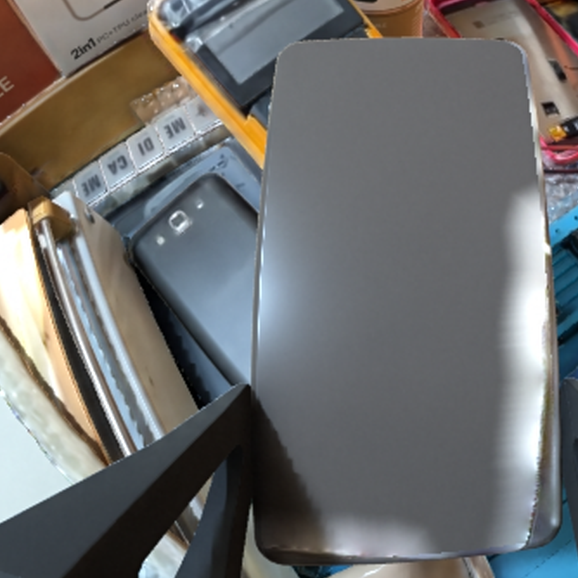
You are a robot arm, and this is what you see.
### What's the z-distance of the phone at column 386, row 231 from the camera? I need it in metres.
0.118 m

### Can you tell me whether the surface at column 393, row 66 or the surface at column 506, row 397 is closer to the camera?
the surface at column 506, row 397

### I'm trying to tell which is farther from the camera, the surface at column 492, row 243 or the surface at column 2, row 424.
the surface at column 2, row 424

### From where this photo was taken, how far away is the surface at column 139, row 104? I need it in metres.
0.311 m

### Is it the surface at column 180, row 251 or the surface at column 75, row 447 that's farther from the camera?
the surface at column 180, row 251

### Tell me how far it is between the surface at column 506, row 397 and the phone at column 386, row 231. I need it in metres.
0.048 m

